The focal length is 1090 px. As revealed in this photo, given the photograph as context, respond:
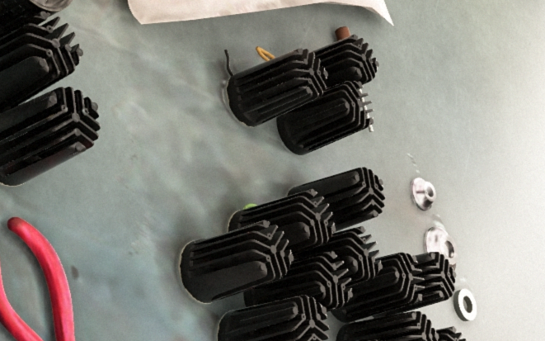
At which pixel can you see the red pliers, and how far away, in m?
[54,275], 0.728 m

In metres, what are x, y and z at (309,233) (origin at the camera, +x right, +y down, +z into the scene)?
(0.028, 0.048, 0.839)

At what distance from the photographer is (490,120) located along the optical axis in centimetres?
127.6

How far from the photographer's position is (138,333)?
785 mm

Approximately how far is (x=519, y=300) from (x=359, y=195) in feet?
1.216

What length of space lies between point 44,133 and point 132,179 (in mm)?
147

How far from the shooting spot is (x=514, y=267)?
4.002ft

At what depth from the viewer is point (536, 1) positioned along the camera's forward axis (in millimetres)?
1473

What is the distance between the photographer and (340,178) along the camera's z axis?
0.917 m

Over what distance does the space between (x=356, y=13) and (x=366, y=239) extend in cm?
31.7

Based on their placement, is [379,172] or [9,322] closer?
[9,322]

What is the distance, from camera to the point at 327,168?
1.010 meters

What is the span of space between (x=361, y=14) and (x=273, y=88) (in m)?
0.265

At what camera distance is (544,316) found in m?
1.239

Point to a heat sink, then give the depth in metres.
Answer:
(298, 331), 0.806 metres

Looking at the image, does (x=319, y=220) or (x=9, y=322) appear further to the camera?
(x=319, y=220)

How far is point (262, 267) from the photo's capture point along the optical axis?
787mm

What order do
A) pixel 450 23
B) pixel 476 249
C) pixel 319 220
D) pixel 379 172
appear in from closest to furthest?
pixel 319 220, pixel 379 172, pixel 476 249, pixel 450 23

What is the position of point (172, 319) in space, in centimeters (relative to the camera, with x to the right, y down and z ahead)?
(-7.4, 11.0, 81.3)
